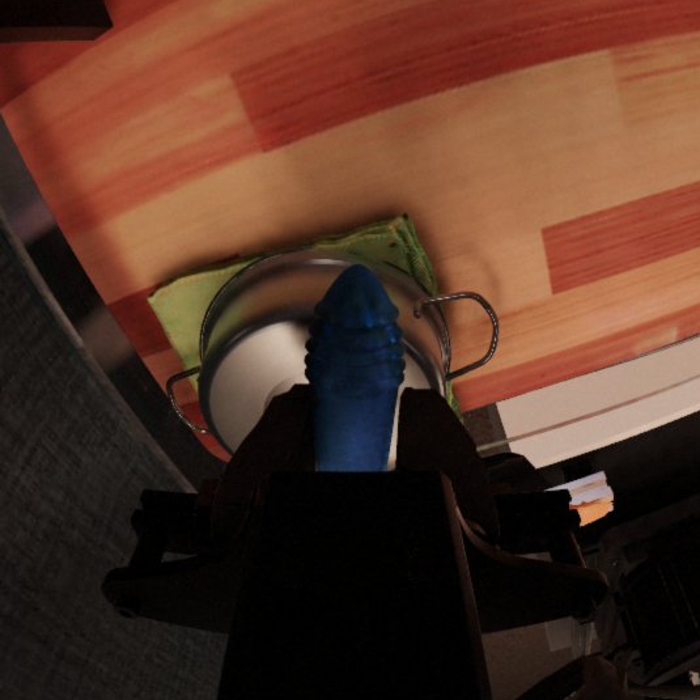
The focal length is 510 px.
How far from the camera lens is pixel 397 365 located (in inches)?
5.05

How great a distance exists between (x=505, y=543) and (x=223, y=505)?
60 millimetres

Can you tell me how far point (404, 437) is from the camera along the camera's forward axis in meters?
0.116

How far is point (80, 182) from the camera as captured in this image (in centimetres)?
16.4

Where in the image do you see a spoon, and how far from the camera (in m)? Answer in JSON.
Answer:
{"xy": [365, 361], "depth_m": 0.123}

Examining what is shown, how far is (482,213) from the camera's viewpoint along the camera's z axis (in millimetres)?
172

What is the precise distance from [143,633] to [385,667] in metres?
0.207

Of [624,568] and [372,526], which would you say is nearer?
[372,526]

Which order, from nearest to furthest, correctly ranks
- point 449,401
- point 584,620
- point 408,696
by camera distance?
point 408,696 < point 449,401 < point 584,620

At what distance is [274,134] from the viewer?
0.156m

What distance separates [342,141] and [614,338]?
14.3 cm

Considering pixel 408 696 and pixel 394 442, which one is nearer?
pixel 408 696

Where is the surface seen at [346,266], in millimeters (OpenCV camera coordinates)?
(-1, -27, 167)

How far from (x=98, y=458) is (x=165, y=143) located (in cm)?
14.1

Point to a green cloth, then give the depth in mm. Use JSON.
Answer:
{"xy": [177, 297], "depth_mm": 182}

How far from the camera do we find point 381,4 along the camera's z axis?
131 millimetres

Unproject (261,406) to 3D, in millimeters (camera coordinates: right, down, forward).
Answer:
(-30, 19, 172)

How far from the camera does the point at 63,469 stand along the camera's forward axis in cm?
18.9

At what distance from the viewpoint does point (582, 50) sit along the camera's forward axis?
0.447ft
